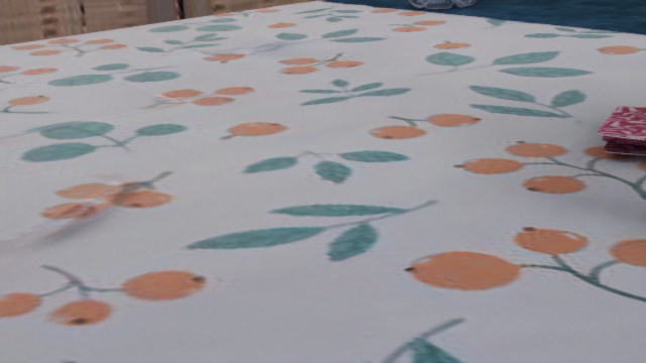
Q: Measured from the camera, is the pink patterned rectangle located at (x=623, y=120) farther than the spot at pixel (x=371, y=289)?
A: Yep
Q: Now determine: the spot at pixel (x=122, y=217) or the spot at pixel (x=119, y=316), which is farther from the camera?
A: The spot at pixel (x=122, y=217)
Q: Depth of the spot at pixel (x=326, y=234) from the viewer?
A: 32.0 centimetres
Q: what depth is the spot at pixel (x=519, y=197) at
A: 34.4 centimetres
